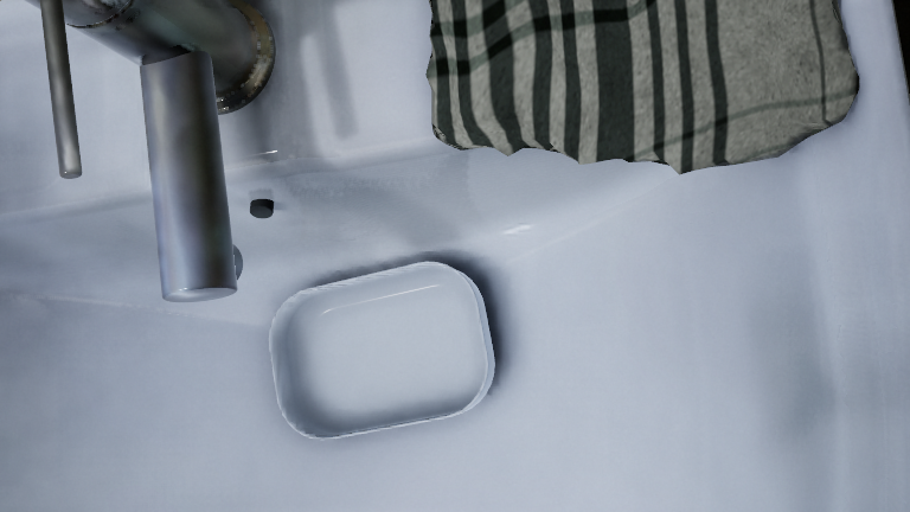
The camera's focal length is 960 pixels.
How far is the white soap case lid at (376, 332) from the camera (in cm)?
50.8
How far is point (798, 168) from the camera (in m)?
0.379
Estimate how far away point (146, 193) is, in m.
0.438
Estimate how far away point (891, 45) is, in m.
0.353
